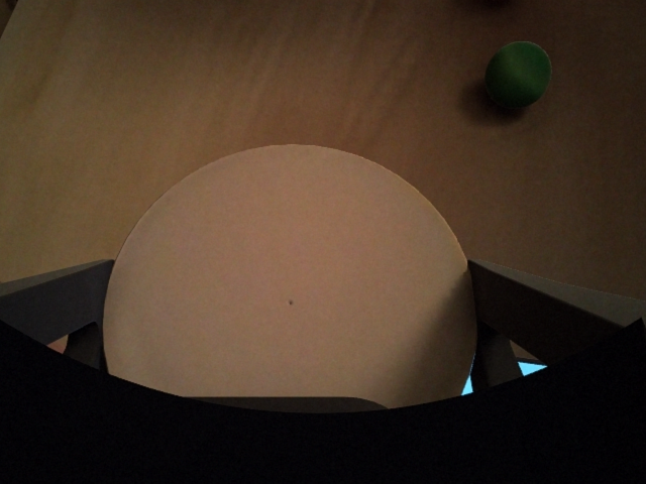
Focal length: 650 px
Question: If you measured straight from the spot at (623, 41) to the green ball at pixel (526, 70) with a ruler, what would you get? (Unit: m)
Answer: 0.077 m

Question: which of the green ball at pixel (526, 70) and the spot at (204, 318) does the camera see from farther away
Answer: the green ball at pixel (526, 70)

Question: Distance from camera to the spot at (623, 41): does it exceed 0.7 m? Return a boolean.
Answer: false

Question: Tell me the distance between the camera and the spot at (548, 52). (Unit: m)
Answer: 0.313 m

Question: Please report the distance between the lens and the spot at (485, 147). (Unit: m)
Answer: 0.289 m

